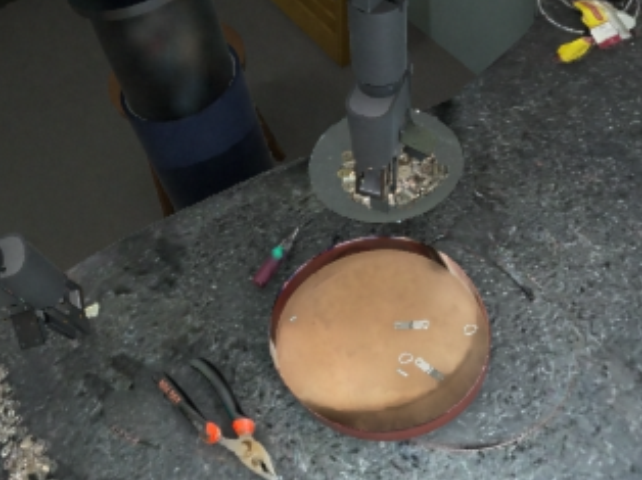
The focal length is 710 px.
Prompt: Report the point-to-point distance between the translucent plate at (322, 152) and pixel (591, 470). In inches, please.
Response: 19.1in.

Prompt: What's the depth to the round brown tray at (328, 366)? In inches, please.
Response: 28.7in.

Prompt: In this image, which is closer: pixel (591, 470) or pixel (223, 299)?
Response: Pixel (591, 470).

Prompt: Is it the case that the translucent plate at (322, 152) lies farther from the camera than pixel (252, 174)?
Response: No.

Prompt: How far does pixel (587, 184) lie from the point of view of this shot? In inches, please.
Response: 31.4in.

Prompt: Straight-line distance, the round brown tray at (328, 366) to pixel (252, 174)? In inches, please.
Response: 16.3in.

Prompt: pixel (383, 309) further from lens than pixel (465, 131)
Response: No.

